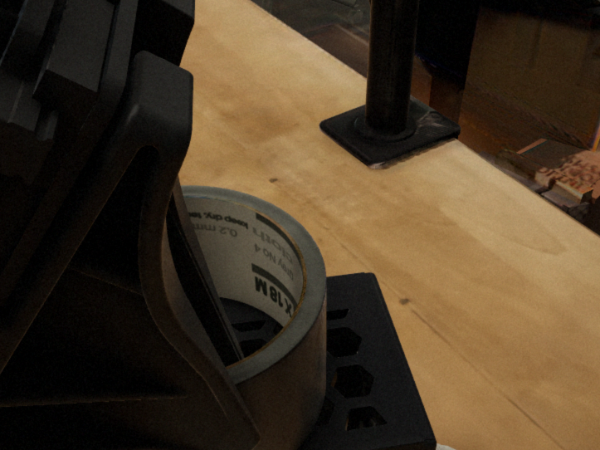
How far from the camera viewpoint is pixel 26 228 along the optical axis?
0.418ft

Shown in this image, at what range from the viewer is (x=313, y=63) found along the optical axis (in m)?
0.724

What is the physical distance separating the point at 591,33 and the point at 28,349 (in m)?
0.924

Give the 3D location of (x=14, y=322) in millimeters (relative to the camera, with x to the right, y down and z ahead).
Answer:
(-51, 17, 138)

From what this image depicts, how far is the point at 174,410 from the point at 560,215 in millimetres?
424

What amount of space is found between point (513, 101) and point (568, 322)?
0.636m

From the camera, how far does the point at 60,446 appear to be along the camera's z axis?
0.594 feet

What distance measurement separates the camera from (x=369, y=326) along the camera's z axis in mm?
277

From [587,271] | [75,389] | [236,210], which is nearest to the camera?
[75,389]

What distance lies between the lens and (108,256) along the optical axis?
14.5 cm

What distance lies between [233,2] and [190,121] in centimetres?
73.9

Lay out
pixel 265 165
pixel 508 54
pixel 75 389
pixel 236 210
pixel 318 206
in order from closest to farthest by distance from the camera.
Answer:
1. pixel 75 389
2. pixel 236 210
3. pixel 318 206
4. pixel 265 165
5. pixel 508 54

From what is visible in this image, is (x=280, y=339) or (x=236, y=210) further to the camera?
(x=236, y=210)

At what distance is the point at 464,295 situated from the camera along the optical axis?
1.608 ft

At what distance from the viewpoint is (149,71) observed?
0.125 metres

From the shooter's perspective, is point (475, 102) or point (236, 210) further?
point (475, 102)

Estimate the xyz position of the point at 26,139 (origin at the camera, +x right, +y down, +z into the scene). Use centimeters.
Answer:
(-3.8, -1.2, 10.8)

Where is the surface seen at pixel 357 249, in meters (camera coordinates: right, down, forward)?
(0.038, 0.016, 0.524)

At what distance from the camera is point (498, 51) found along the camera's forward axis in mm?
1025

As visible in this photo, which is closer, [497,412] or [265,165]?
[497,412]

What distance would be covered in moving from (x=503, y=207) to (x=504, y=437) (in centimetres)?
19.9

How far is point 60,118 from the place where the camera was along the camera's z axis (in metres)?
0.115
